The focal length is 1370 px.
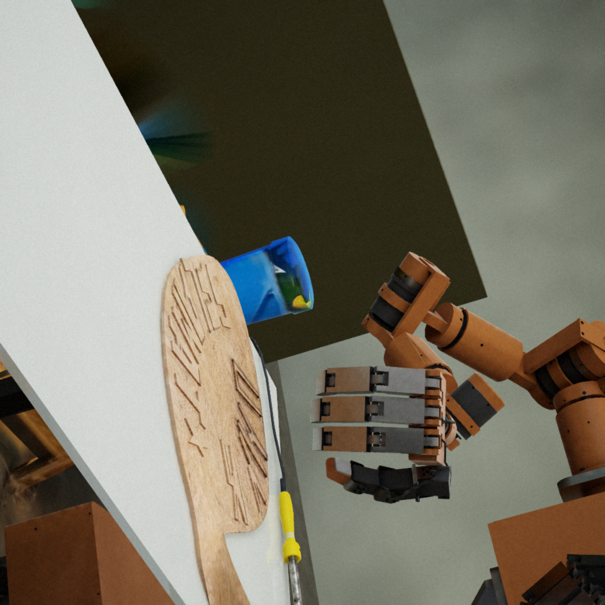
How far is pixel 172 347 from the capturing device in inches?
59.37

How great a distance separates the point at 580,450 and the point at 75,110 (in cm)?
113.7

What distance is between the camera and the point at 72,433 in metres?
1.166

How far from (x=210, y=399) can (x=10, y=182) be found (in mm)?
482

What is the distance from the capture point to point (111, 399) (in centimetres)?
128.6

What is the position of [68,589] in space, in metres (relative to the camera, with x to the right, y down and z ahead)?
(-0.364, 0.447, 2.131)

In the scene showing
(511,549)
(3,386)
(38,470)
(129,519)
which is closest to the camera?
(129,519)

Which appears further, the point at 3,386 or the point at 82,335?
the point at 3,386

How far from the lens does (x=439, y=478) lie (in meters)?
1.792

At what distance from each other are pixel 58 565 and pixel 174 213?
71.4cm

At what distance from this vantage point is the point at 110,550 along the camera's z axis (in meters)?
2.203

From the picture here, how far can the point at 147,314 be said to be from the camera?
148.1 centimetres

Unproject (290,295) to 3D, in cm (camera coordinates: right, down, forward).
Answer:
(-2.1, -1.3, 249.0)

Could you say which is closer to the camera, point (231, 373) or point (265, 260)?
point (231, 373)

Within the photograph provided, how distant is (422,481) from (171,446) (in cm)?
47.9

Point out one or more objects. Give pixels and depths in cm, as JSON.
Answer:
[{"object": "yellow wood-burning pen", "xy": [294, 552], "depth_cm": 172.9}, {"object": "black cord", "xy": [266, 379], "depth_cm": 191.4}, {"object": "brown fish-shaped board", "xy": [218, 434], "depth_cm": 159.6}]

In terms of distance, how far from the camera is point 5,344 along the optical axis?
108.2cm

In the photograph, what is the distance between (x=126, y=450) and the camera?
50.60 inches
